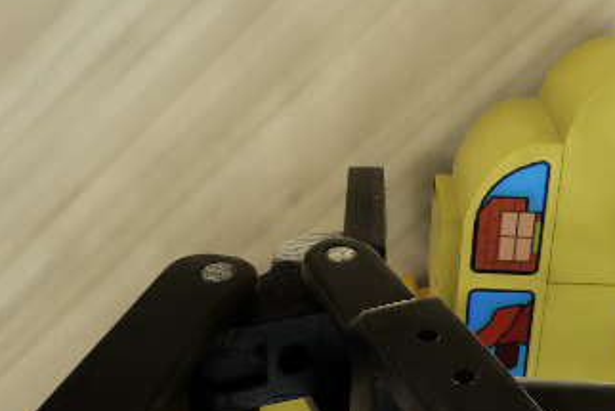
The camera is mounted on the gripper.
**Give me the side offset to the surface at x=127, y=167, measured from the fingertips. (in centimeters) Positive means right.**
-9.3

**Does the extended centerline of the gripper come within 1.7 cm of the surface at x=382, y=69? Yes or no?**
No.

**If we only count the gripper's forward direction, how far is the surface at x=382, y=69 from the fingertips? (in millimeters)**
22

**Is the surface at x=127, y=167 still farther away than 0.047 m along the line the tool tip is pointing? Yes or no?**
No.

